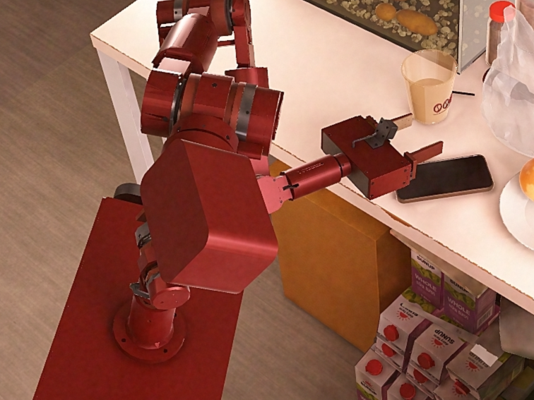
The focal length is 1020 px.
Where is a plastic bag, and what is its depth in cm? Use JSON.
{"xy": [530, 96], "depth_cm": 159.7}
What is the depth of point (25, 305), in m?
2.643
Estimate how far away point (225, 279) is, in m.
0.808
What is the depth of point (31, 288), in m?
2.679
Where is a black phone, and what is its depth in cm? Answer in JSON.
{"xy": [469, 169], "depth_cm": 163.6}
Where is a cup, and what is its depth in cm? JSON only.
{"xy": [437, 85], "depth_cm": 164.7}
